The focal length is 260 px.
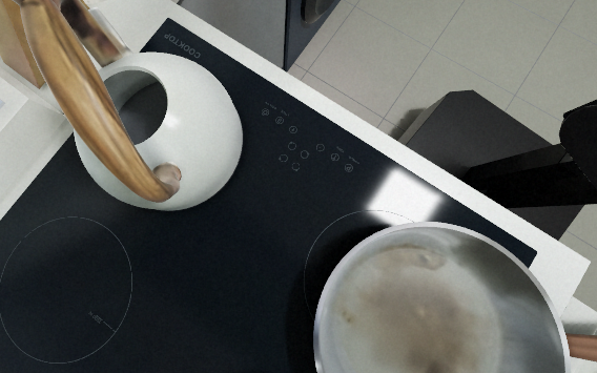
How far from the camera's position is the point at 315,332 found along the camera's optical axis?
287 mm

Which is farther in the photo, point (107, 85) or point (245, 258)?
point (245, 258)

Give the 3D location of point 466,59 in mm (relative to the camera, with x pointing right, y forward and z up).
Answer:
(815, 1429, 642)

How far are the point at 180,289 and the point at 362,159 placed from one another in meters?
0.294

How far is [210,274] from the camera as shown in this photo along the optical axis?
1.085ft

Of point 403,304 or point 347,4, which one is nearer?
point 403,304

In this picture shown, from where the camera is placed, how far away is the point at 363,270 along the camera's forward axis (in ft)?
1.128

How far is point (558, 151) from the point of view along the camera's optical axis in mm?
754

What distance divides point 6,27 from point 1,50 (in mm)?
76

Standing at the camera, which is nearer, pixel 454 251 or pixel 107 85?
pixel 107 85

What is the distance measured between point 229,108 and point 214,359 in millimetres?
306

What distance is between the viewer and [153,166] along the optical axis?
0.775ft

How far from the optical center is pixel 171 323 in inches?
12.57

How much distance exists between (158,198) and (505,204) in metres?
1.125

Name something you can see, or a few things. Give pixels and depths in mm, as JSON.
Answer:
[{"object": "white kettle", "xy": [132, 104], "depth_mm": 338}, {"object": "grey frying pan", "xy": [421, 365], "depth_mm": 337}]

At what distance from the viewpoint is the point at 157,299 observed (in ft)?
1.051

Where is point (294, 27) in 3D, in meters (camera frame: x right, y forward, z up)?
(-0.026, 1.059, 0.653)

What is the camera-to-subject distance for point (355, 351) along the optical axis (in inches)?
13.05
